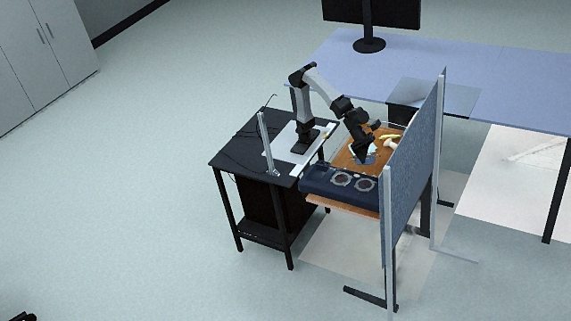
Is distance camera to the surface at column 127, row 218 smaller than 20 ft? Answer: Yes
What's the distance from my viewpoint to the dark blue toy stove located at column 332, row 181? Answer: 7.3 ft
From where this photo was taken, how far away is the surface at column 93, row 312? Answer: 9.1 ft
